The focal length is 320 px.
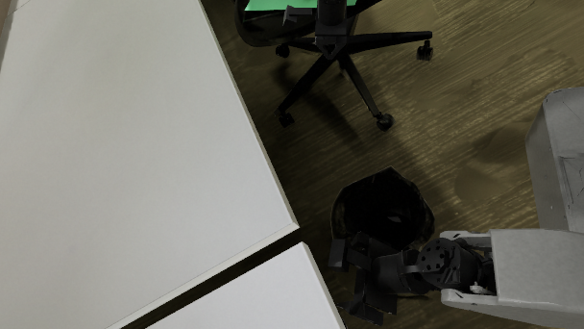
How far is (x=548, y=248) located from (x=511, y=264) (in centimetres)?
4.2

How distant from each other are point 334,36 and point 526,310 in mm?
562

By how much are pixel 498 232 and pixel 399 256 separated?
12.7cm

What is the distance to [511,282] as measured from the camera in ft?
1.180

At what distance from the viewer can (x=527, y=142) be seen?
0.937 m

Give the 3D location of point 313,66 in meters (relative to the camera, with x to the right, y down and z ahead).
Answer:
(0.090, -0.397, 1.309)

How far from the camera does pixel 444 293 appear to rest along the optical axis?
1.311 ft

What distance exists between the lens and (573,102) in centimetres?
78.7

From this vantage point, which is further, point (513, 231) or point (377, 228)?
point (377, 228)

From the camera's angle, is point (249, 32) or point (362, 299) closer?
point (362, 299)

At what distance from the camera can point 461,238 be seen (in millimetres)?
425

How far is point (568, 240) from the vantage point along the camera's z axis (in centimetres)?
35.9

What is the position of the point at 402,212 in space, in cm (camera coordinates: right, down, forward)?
(33.2, 14.2, 95.8)

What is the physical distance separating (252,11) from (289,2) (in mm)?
135

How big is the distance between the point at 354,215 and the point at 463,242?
19.31 inches

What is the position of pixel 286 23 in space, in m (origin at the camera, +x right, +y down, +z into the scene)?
(-0.010, -0.303, 0.692)

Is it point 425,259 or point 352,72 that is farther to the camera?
point 352,72

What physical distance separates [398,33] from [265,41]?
1.963 feet

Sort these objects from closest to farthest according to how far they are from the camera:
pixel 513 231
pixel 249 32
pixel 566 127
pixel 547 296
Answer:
1. pixel 547 296
2. pixel 513 231
3. pixel 566 127
4. pixel 249 32

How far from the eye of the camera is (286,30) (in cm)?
94.1

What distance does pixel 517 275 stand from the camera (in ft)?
1.182

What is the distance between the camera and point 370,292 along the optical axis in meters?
0.487

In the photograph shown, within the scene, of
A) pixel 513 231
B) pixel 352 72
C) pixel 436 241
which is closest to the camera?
pixel 513 231
